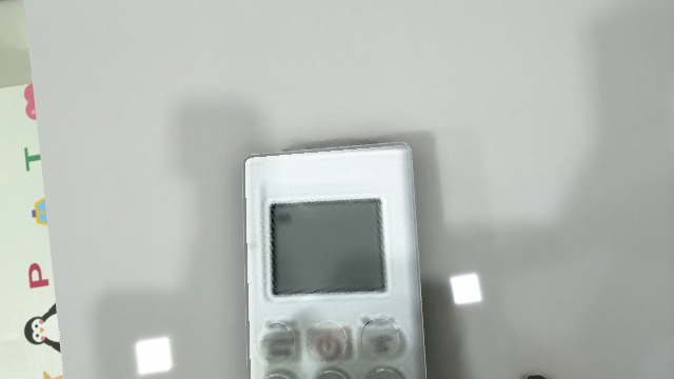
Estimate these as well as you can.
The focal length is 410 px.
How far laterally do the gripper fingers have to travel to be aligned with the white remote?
Left: 0.4 centimeters.
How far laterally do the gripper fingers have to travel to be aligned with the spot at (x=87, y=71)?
Left: 10.7 centimeters.
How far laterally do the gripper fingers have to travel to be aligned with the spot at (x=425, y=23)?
Right: 2.0 centimeters.
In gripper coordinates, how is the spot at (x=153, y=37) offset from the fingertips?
Left: 8.2 centimeters / up: 8.2 centimeters / forward: 8.6 centimeters.
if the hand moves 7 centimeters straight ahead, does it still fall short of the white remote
Nope.
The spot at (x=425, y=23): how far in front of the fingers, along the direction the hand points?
8.7 centimeters.
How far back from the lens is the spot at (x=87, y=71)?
15.5 centimeters.
